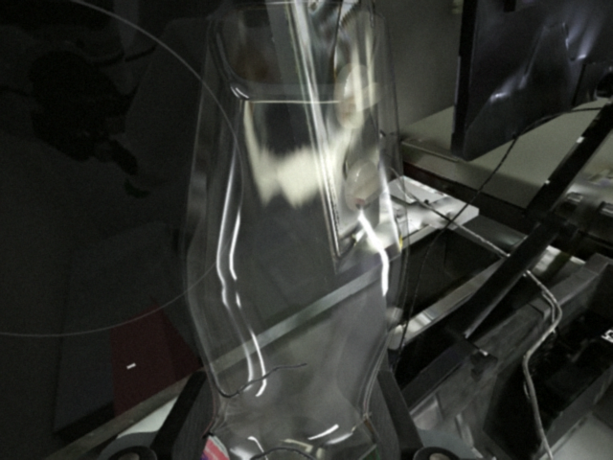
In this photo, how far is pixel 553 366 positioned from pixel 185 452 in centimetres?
96.6

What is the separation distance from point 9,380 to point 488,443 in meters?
1.33

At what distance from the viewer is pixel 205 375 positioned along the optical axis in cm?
11.3

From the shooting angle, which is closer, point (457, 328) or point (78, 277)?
point (78, 277)

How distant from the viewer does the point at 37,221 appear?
190 millimetres

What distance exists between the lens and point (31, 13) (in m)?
0.15

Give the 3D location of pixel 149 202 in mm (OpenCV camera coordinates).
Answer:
(-103, -18, 216)

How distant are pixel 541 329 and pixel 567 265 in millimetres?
195

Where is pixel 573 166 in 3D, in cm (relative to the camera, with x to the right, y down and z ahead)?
(36.7, -8.8, 45.4)

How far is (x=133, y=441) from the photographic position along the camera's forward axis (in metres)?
0.09

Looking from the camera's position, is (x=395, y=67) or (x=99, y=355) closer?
(x=99, y=355)

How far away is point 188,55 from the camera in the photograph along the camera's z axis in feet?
0.62

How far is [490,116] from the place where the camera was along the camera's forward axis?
41.2cm

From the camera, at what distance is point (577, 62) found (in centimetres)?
45.2

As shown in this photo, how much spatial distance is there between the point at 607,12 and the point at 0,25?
25.12 inches

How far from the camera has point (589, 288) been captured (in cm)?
86.3

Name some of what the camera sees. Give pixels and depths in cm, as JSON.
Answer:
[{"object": "clear bottle", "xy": [269, 313], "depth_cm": 9.6}]

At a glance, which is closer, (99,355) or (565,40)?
(99,355)
